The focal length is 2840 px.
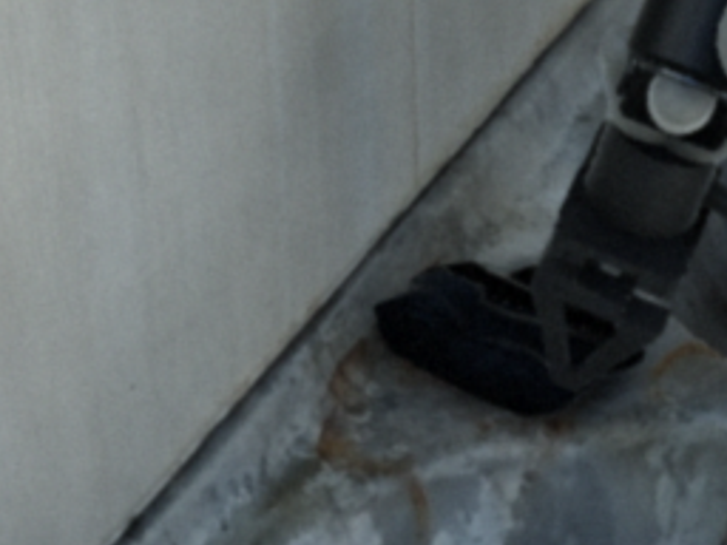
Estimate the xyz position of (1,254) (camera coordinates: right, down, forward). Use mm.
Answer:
(-153, -8, 1214)

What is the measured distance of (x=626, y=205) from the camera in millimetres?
1346

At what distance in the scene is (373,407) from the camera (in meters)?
1.518

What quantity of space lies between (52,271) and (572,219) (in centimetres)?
25.4

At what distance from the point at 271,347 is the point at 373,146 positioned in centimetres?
13.0

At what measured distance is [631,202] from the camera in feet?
4.409

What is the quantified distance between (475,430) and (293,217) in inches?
5.91

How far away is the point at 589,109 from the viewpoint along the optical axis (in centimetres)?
173.7

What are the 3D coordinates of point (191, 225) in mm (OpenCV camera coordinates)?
(-82, -22, 1364)

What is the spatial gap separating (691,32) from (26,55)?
0.919ft

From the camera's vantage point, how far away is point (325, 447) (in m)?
1.493

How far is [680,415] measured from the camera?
59.12 inches

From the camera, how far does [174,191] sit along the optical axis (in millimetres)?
1340

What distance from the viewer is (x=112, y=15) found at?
1.244 metres

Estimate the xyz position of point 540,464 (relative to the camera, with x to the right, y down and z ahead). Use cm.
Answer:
(9.4, 10.1, 149.8)

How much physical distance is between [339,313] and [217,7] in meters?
0.255

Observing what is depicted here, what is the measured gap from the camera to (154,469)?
139.7cm
